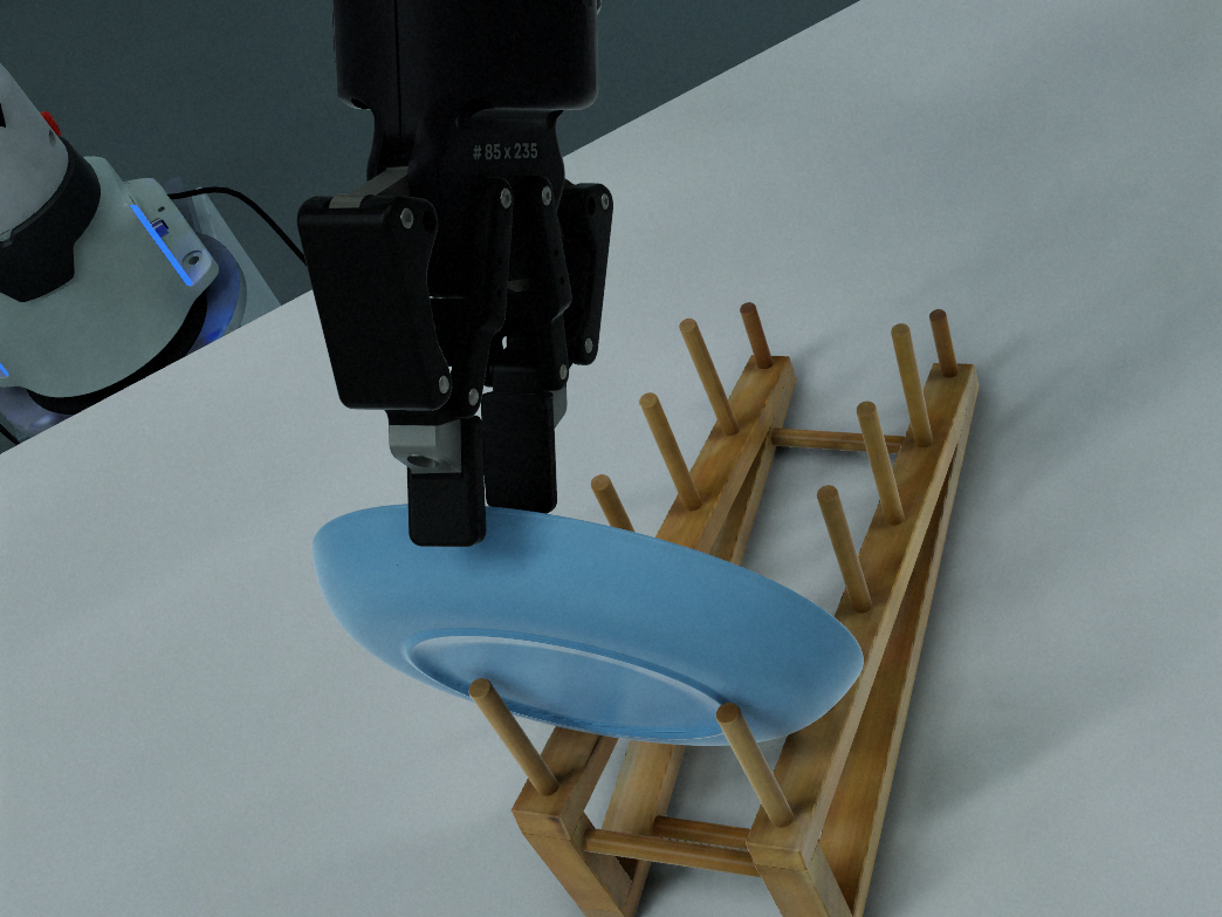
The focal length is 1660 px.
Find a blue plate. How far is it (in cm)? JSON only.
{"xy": [587, 613], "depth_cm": 50.7}
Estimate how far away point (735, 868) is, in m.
0.629
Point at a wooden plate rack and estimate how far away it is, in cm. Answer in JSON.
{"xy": [832, 760], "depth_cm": 63.1}
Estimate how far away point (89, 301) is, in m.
1.157
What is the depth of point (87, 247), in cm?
114.3
